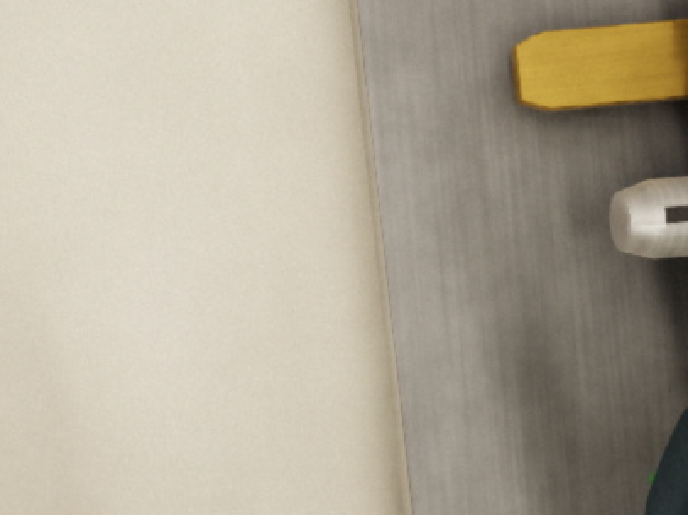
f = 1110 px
- Given the spot at (87,458) and the shaft at (636,225), return the one closer to the camera.
= shaft at (636,225)
- How far does the camera sit from the spot at (506,289)? [meters] Digits only.
= 0.202
- Estimate the distance from the camera to the spot at (31,181). [meters] Digits only.
= 0.207
- Tell me how far into the scene the spot at (526,250) sits, measured from the camera. [meters] Digits only.
= 0.203
- Where along the depth axis is the spot at (257,336), counting from the camera? [meters] Digits only.
= 0.209
- Please determine how far apart the spot at (533,267) and the shaft at (636,225) are. [meters] Digits only.
= 0.039
- What is the depth value of the spot at (433,395)? [meters] Digits only.
= 0.199
